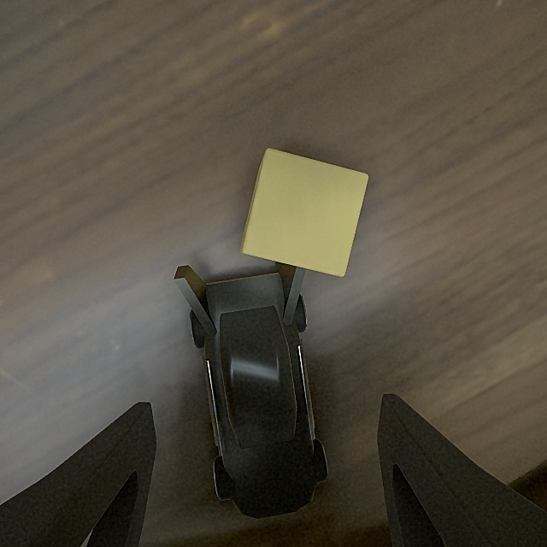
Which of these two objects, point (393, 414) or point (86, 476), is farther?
point (393, 414)

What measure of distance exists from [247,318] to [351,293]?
36mm

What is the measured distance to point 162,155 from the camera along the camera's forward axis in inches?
5.35

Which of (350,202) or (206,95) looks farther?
(206,95)

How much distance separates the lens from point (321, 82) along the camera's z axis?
0.456 feet

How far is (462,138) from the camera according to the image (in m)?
0.144

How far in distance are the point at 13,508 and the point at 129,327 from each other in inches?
2.84

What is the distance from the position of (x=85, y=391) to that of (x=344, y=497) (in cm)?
8.3

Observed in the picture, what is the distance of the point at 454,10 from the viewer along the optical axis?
0.465 ft

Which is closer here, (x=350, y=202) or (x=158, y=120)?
(x=350, y=202)

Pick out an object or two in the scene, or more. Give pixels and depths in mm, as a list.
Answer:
- black toy car [251,433]: 126 mm
- yellow cube [297,220]: 114 mm

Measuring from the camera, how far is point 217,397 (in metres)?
0.128

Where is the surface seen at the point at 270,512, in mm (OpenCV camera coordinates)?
(-1, 67, 134)

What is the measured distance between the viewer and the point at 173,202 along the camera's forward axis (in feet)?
0.448

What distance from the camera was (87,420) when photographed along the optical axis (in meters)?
0.137

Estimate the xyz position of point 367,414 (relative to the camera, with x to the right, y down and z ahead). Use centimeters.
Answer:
(2.8, 4.3, 14.5)

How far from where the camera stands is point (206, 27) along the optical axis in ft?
0.444

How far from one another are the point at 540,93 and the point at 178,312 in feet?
0.417
